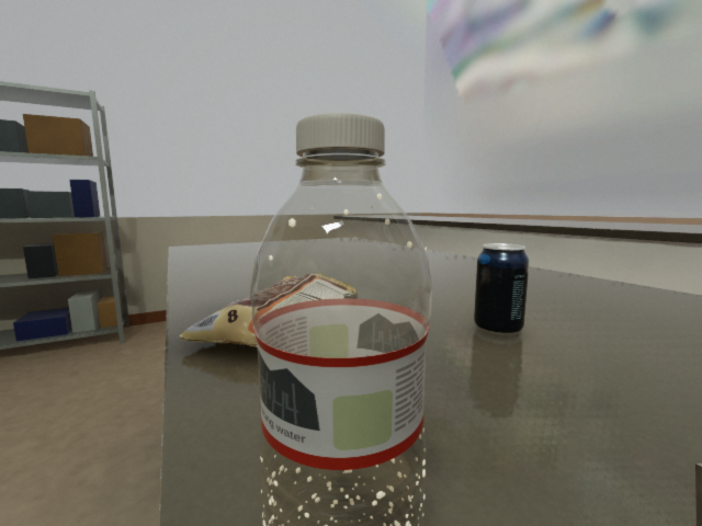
Measured at the fingertips, my distance to the water bottle at (325, 449) is 25 mm.
For the fingers to line up with the dark blue soda can at (508, 283), the hand should shift 209 mm right.
For a straight-on approach to the surface at (303, 147), shift the end effector 12 mm left and 86 mm up.
